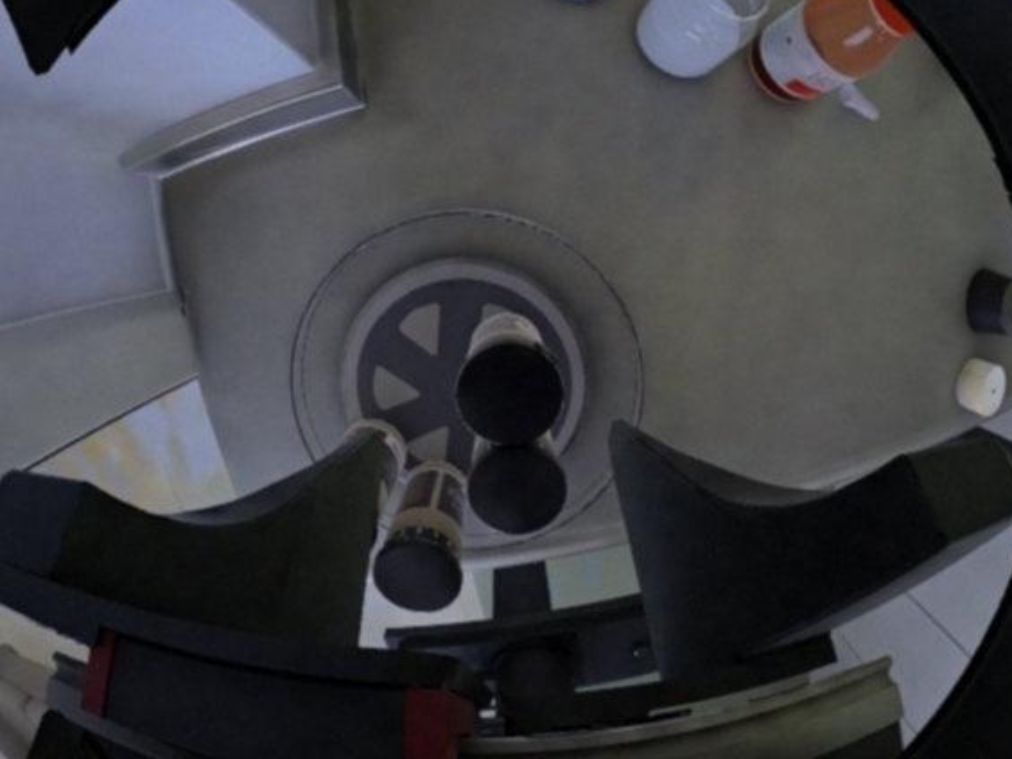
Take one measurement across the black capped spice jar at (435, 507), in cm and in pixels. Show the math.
Real size ≈ 3.8 cm
Endpoints: (400, 497), (466, 516)
Size in the image = sqrt((466 - 400)^2 + (516 - 497)^2) = 69 px
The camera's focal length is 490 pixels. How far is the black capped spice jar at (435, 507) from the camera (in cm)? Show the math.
Depth = focal length * real size / size in the image = 490 * 3.8 / 69 = 27.0 cm
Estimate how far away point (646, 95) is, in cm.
26.8
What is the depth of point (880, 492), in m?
0.04
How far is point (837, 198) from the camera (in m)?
0.28
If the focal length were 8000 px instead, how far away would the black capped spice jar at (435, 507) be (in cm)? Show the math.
Depth = focal length * real size / size in the image = 8000 * 3.8 / 69 = 440.6 cm
